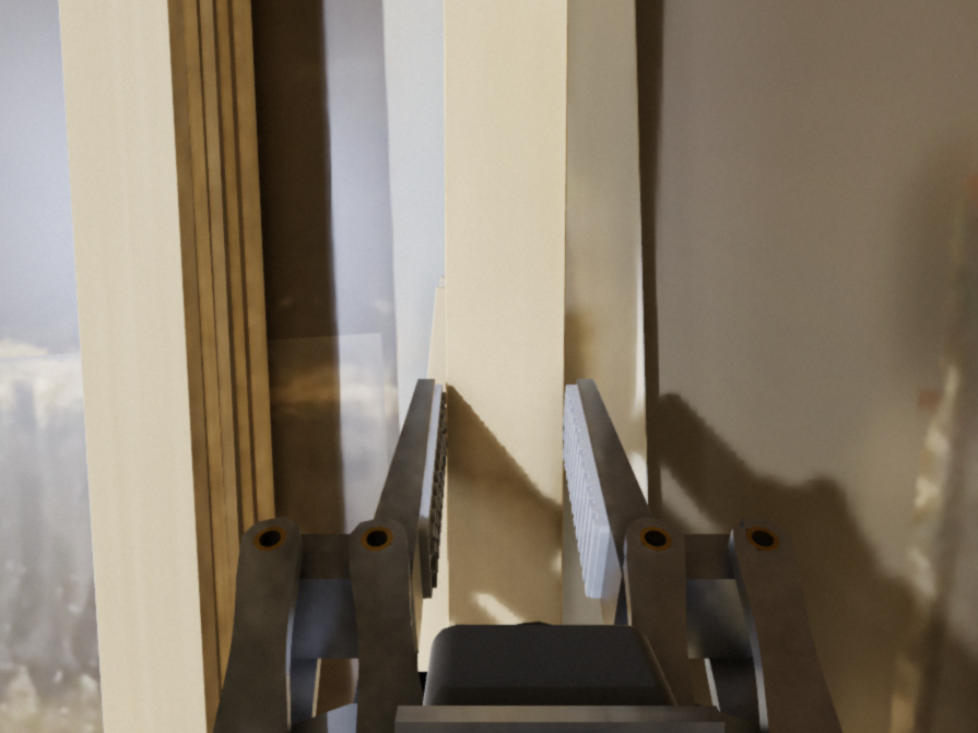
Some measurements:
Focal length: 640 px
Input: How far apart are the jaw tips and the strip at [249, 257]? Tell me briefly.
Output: 5.0 in away.
